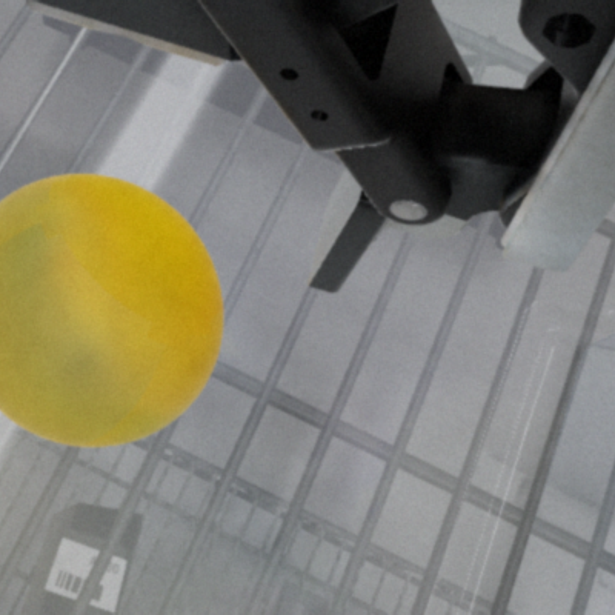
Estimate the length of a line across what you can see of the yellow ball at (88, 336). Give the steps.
Actual span ≈ 6.4 cm
Endpoints: (88, 174), (88, 447)
Apparent span = 447 - 174 = 273 px
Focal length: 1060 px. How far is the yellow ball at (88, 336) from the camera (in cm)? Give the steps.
Depth = focal length * actual span / apparent span = 1060 * 6.4 / 273 = 24.8 cm
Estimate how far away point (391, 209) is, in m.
0.169
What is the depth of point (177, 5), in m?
0.143
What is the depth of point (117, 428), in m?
0.239
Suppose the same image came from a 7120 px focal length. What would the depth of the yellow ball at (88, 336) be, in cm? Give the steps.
Depth = focal length * actual span / apparent span = 7120 * 6.4 / 273 = 166.9 cm
